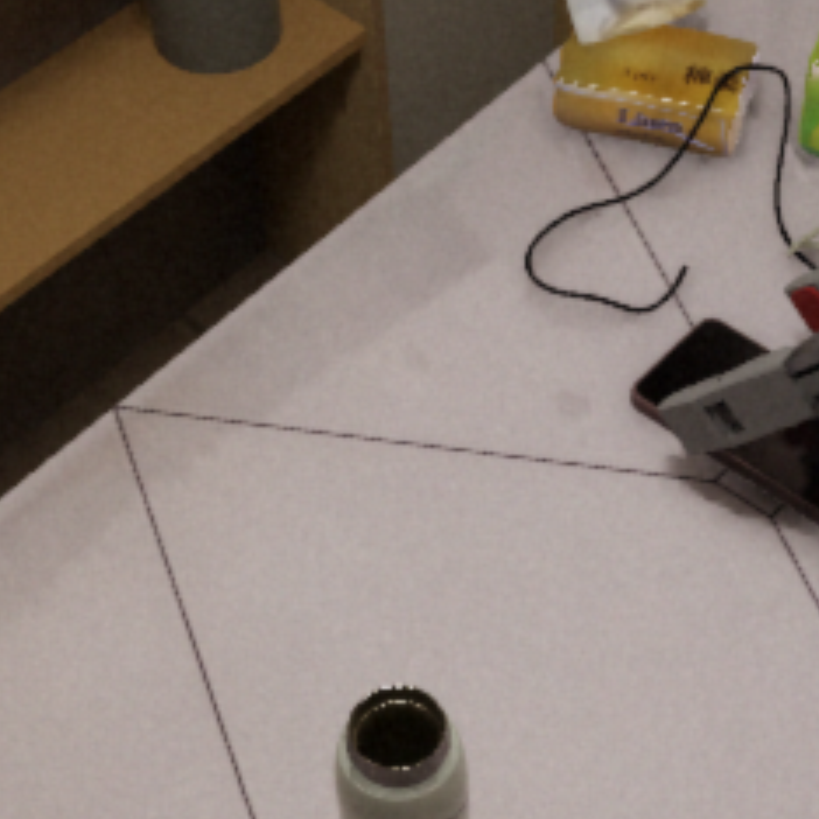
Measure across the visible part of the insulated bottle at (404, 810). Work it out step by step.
True size ≈ 6.3 cm
Endpoints: (339, 814), (468, 808)
Apparent size = sqrt((468 - 339)^2 + (814 - 808)^2) = 129 px
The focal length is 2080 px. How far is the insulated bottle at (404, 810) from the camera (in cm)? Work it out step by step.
Distance from the camera = focal length * true size / apparent size = 2080 * 6.3 / 129 = 101.6 cm
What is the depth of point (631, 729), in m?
1.176
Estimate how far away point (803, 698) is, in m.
1.190
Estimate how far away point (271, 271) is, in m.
2.380
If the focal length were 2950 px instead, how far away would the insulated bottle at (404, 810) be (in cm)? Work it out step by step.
Distance from the camera = focal length * true size / apparent size = 2950 * 6.3 / 129 = 144.1 cm
